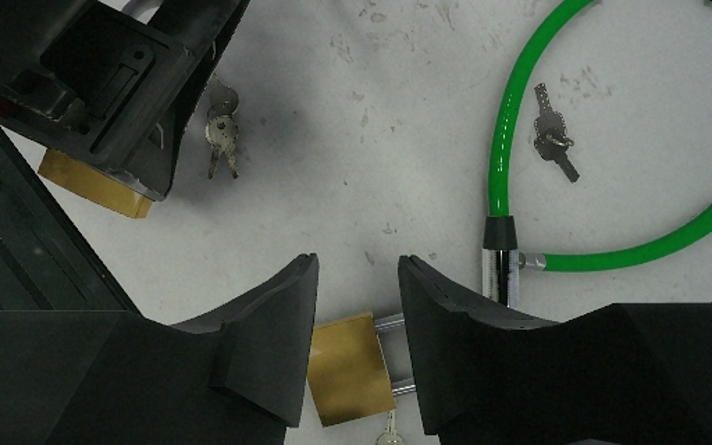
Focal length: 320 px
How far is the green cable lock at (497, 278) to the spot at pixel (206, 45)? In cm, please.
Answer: Roughly 20.1 cm.
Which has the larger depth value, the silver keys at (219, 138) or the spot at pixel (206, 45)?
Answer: Farther: the silver keys at (219, 138)
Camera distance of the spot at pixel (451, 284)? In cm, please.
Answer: The spot at pixel (451, 284) sits about 10.3 cm away.
